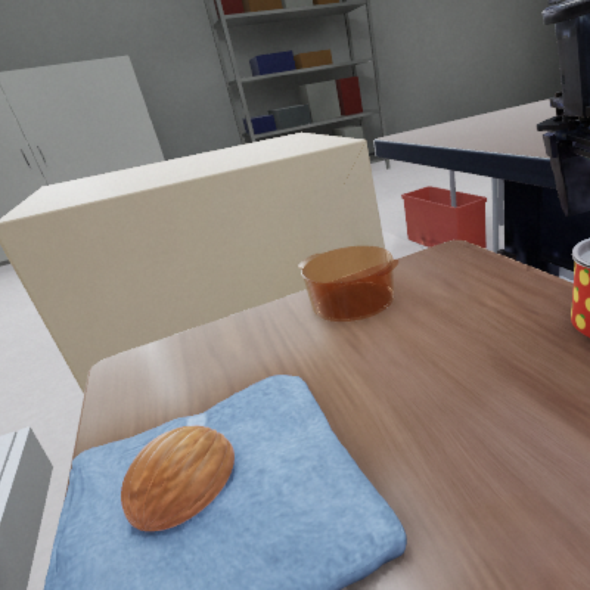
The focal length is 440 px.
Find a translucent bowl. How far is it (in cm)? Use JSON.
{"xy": [354, 291], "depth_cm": 36.3}
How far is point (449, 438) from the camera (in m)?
0.25
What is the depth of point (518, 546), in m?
0.19
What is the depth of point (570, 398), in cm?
25.9
